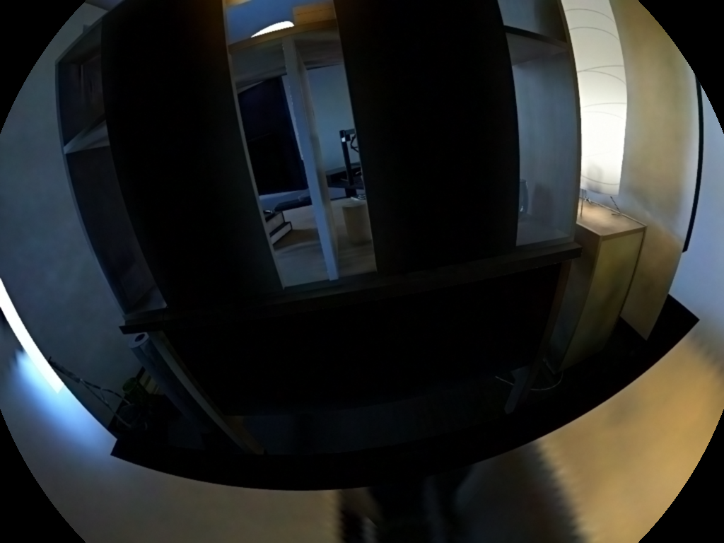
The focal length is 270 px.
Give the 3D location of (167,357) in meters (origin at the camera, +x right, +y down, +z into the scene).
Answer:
(-0.536, 0.237, 0.574)

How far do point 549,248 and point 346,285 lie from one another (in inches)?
18.63

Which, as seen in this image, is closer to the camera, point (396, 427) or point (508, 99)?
point (508, 99)

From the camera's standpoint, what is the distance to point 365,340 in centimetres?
60.6

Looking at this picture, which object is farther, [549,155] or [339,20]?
[549,155]

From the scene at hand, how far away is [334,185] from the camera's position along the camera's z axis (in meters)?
1.708

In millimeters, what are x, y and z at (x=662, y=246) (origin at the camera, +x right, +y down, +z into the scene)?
(1456, -122, 692)

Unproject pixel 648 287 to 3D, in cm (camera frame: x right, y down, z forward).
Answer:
(149.1, 8.3, 80.6)

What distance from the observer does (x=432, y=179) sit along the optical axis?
0.430m

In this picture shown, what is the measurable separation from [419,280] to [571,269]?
739 millimetres

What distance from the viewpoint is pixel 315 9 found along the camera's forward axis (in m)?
0.297

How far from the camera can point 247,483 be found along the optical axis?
76.7cm

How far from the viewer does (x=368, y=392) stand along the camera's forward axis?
0.702 meters

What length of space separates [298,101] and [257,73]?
23.0cm

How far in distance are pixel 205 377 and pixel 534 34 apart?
1.164m

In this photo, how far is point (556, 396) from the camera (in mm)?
824

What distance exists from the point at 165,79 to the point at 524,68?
2.722 feet

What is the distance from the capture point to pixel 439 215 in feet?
1.515

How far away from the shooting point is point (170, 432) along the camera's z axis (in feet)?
3.172

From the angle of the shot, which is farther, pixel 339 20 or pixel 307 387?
pixel 307 387

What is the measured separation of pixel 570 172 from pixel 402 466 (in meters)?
1.076

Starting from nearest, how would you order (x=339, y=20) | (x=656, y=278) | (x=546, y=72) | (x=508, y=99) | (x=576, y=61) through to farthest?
1. (x=339, y=20)
2. (x=508, y=99)
3. (x=546, y=72)
4. (x=576, y=61)
5. (x=656, y=278)

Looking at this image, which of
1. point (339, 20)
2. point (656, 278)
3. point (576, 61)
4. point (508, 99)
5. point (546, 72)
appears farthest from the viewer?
point (656, 278)
